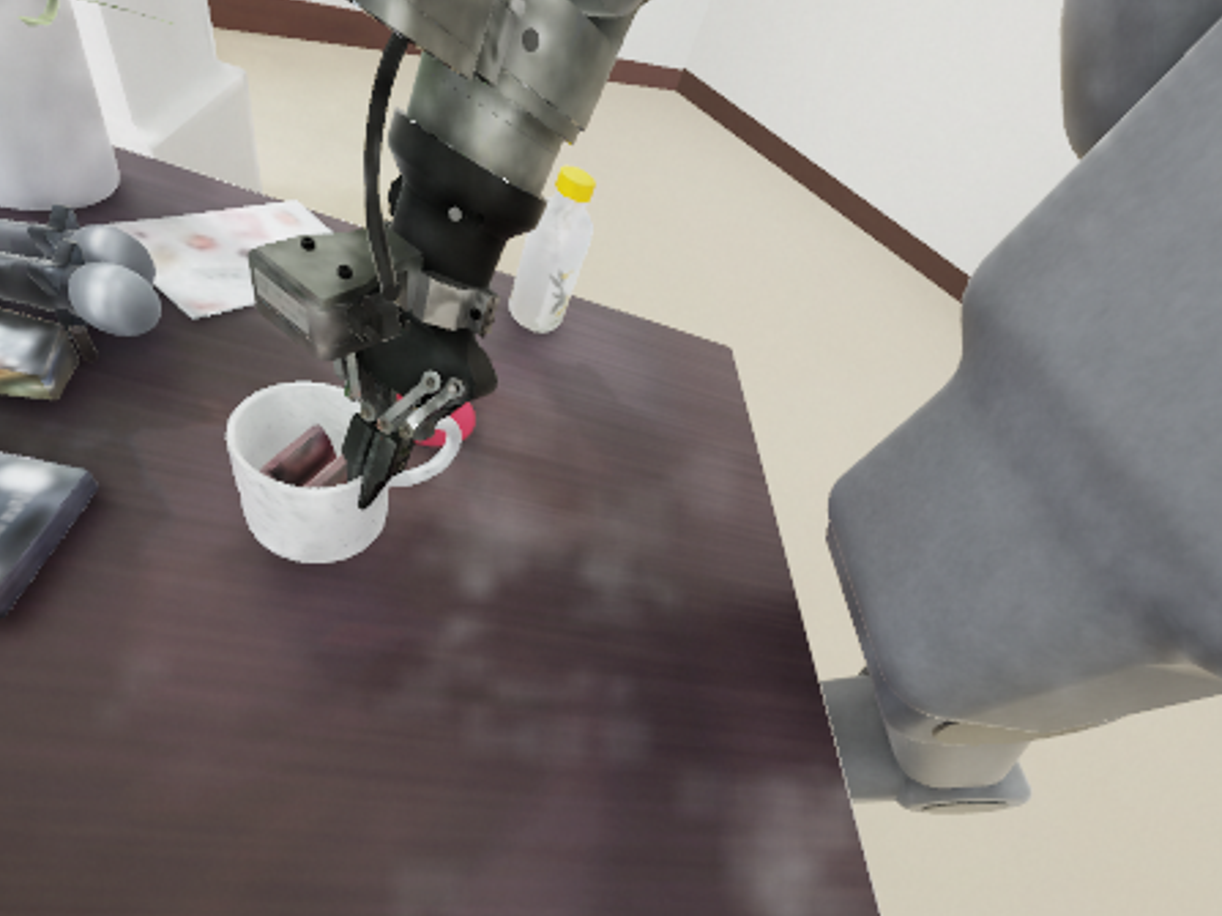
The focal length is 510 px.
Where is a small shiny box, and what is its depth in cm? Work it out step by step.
Pixel: (34, 362)
Edges: (14, 396), (33, 317)
Size in the image = sqrt((33 - 14)**2 + (396 - 317)**2) = 81 px
True size ~ 6.1 cm
Depth = focal length * true size / size in the image = 510 * 6.1 / 81 = 38.4 cm
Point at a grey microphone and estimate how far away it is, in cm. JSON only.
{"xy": [72, 302], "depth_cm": 39.4}
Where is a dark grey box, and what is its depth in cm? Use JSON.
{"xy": [25, 515], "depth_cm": 32.2}
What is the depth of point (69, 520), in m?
0.341
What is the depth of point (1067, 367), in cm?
26.1
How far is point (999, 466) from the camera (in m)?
0.302
